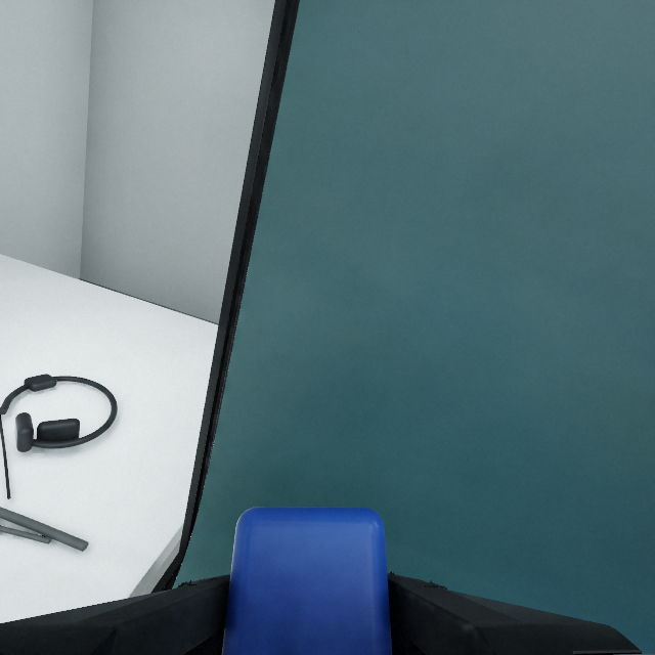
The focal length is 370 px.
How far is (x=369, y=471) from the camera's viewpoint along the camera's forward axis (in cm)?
27.8

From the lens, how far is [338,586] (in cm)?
10.3

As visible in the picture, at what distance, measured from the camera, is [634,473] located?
0.238 meters

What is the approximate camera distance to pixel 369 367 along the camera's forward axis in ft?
0.844

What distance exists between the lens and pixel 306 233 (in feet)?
0.793

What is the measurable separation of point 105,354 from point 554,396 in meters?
0.747

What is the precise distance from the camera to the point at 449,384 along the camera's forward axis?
24.9cm

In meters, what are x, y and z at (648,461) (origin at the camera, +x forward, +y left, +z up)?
(0.234, -0.202, -0.084)

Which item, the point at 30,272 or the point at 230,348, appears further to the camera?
the point at 30,272

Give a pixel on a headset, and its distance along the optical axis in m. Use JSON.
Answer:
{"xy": [68, 432], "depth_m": 0.477}

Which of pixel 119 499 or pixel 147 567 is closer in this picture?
pixel 147 567

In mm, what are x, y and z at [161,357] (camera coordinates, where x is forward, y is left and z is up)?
(761, 340, -62)

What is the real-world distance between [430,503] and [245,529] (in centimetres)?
20.4

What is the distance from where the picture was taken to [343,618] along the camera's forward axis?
0.327ft

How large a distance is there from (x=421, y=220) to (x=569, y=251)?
86 millimetres

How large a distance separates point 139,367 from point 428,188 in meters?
0.657

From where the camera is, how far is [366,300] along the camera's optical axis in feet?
0.805

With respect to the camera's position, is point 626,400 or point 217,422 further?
point 217,422
